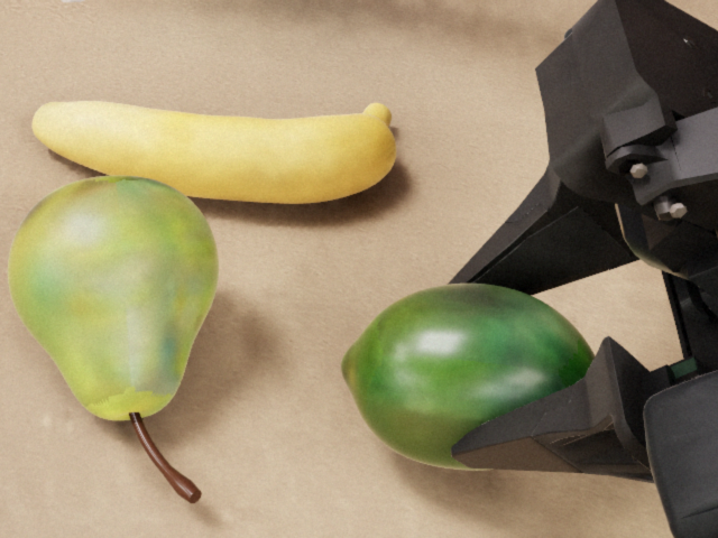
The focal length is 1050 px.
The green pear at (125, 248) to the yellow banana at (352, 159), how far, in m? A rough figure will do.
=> 0.14 metres
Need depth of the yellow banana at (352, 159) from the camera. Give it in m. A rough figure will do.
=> 0.43 metres
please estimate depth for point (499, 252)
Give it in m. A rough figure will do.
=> 0.34 metres
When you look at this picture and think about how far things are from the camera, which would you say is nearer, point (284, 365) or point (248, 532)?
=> point (248, 532)
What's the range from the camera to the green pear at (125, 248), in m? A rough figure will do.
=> 0.33 metres
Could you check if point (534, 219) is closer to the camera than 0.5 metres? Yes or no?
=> yes
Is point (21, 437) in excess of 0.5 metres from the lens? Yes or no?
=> no
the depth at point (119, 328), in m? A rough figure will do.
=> 0.33 metres
